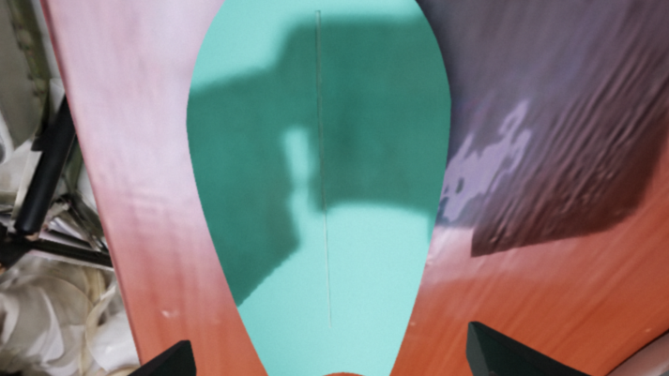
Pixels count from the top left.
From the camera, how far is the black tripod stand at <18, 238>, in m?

0.433 m

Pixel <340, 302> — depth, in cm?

14.7 cm

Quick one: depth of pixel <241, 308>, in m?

0.124 m

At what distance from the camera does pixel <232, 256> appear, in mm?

112 mm

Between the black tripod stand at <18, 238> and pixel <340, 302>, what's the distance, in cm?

50.6 cm

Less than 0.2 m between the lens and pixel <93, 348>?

nope

